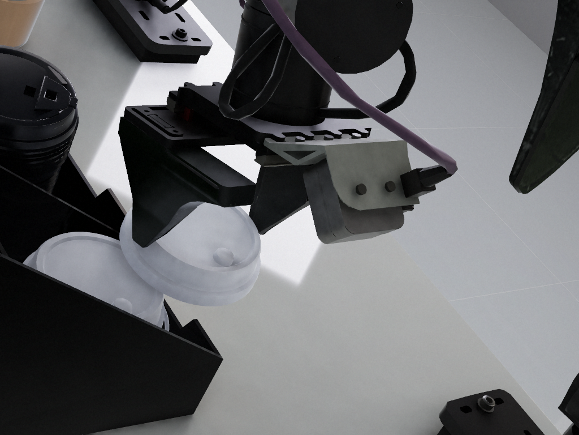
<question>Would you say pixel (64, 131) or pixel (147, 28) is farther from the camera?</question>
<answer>Pixel (147, 28).</answer>
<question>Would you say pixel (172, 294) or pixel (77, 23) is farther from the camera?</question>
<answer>Pixel (77, 23).</answer>
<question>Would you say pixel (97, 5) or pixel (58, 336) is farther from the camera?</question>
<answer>Pixel (97, 5).</answer>
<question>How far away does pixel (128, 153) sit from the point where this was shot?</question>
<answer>0.67 m.</answer>
